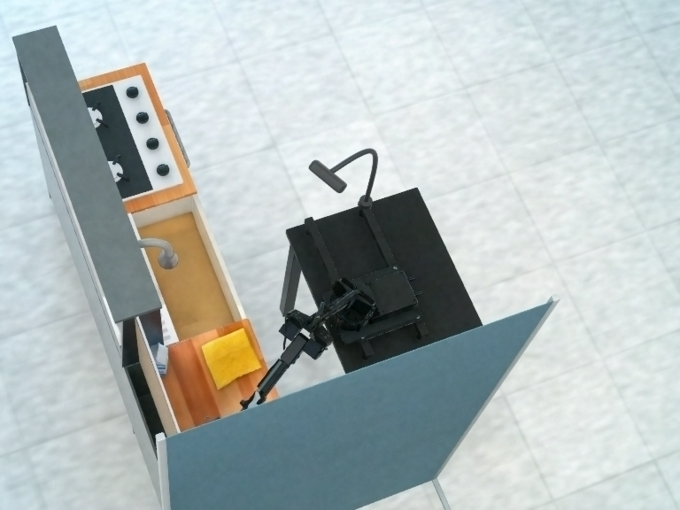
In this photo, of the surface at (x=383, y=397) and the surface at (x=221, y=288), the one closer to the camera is the surface at (x=383, y=397).
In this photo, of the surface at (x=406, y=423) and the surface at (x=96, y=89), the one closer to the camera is the surface at (x=406, y=423).
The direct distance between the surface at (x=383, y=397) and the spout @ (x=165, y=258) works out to 0.69 m.
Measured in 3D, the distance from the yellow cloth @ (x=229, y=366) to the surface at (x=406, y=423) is 0.46 m.
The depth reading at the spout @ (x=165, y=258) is 2.79 m.
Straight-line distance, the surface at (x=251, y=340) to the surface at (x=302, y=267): 0.23 m.
